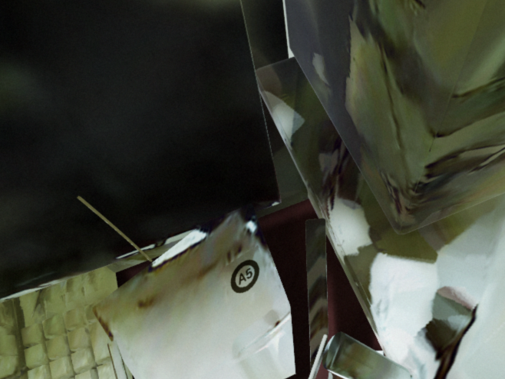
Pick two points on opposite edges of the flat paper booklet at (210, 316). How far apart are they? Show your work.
Physical span: about 15.3 cm
Edge pixels: (122, 359), (281, 283)
Span in pixels = sqrt((281 - 122)^2 + (359 - 283)^2) = 176 px
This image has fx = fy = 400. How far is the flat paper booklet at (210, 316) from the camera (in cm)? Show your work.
Depth = focal length * physical span / span in pixels = 400 * 15.3 / 176 = 34.8 cm
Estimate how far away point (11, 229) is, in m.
0.273
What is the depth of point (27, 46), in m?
0.177
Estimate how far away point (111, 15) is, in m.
0.179
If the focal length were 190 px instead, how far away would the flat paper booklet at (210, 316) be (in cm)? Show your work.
Depth = focal length * physical span / span in pixels = 190 * 15.3 / 176 = 16.5 cm
